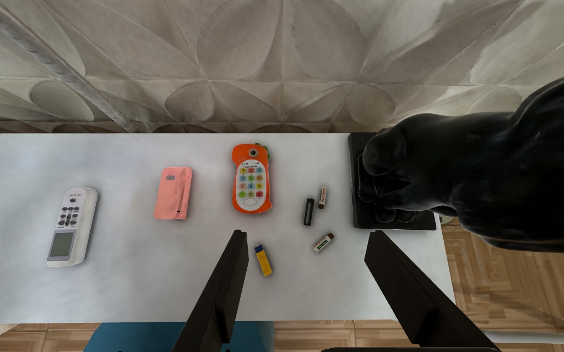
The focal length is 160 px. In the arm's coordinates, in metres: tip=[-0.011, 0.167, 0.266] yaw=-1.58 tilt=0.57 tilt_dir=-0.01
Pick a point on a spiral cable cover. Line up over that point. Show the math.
Spiral cable cover: at (27, 42)
Going straight down, the gripper lands at: (289, 224)
Offset right in the image ≈ -0.313 m
Offset up in the image ≈ 0.213 m
Image right, in the arm's axes = (cos(yaw), sin(yaw)) = (cos(-1.58), sin(-1.58)) = (-0.009, -1.000)
Image up, in the arm's axes = (-sin(yaw), cos(yaw)) = (1.000, -0.009)
Move = offset right × image right + offset up × image up = -0.313 × (-0.009, -1.000) + 0.213 × (1.000, -0.009) = (0.216, 0.311) m
Goal = tip + move = (-0.011, 0.167) + (0.216, 0.311) = (0.205, 0.478) m
Distance to move = √(0.216² + 0.311²) = 0.379 m
Lined up already (within 0.02 m)? 0.379 ≥ 0.02, so no
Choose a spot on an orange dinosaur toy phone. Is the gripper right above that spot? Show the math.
Orange dinosaur toy phone: at (249, 157)
Going straight down, the gripper lands at: (289, 224)
Offset right in the image ≈ -0.076 m
Offset up in the image ≈ 0.123 m
Image right, in the arm's axes = (cos(yaw), sin(yaw)) = (cos(-1.58), sin(-1.58)) = (-0.009, -1.000)
Image up, in the arm's axes = (-sin(yaw), cos(yaw)) = (1.000, -0.009)
Move = offset right × image right + offset up × image up = -0.076 × (-0.009, -1.000) + 0.123 × (1.000, -0.009) = (0.124, 0.075) m
Goal = tip + move = (-0.011, 0.167) + (0.124, 0.075) = (0.113, 0.242) m
Distance to move = √(0.124² + 0.075²) = 0.145 m
Lined up (within 0.02 m)? 0.145 ≥ 0.02, so no
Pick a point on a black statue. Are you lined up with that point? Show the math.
Black statue: at (502, 180)
Going straight down, the gripper lands at: (289, 224)
Offset right in the image ≈ 0.134 m
Offset up in the image ≈ 0.041 m
Image right, in the arm's axes = (cos(yaw), sin(yaw)) = (cos(-1.58), sin(-1.58)) = (-0.009, -1.000)
Image up, in the arm's axes = (-sin(yaw), cos(yaw)) = (1.000, -0.009)
Move = offset right × image right + offset up × image up = 0.134 × (-0.009, -1.000) + 0.041 × (1.000, -0.009) = (0.040, -0.134) m
Goal = tip + move = (-0.011, 0.167) + (0.040, -0.134) = (0.029, 0.033) m
Distance to move = √(0.040² + (-0.134)²) = 0.140 m
Lined up (within 0.02 m)? 0.140 ≥ 0.02, so no
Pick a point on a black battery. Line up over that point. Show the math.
Black battery: at (307, 223)
Going straight down, the gripper lands at: (289, 224)
Offset right in the image ≈ 0.031 m
Offset up in the image ≈ 0.002 m
Image right, in the arm's axes = (cos(yaw), sin(yaw)) = (cos(-1.58), sin(-1.58)) = (-0.009, -1.000)
Image up, in the arm's axes = (-sin(yaw), cos(yaw)) = (1.000, -0.009)
Move = offset right × image right + offset up × image up = 0.031 × (-0.009, -1.000) + 0.002 × (1.000, -0.009) = (0.002, -0.031) m
Goal = tip + move = (-0.011, 0.167) + (0.002, -0.031) = (-0.009, 0.136) m
Distance to move = √(0.002² + (-0.031)²) = 0.031 m
Lined up already (within 0.02 m)? 0.031 ≥ 0.02, so no
